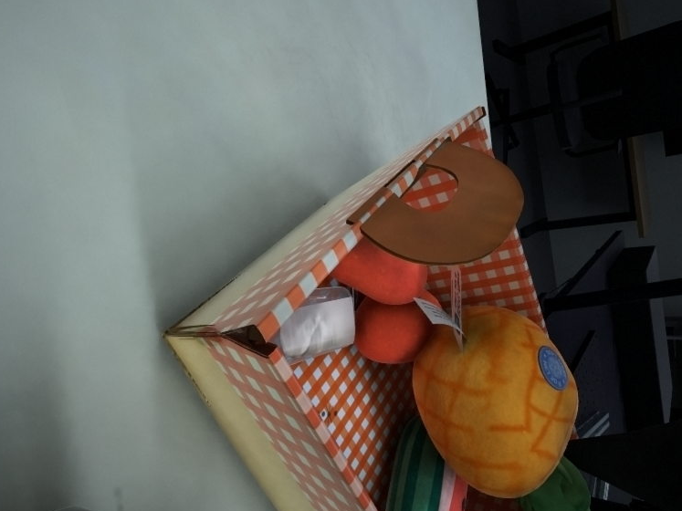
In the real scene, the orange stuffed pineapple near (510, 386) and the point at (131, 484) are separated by 17cm, point to point.
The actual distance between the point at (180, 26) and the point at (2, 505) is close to 20cm.
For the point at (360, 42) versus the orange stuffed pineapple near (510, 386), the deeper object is the point at (360, 42).
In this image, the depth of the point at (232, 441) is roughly 20cm.
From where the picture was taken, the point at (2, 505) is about 14cm away.
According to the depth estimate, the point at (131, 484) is 17cm from the camera.
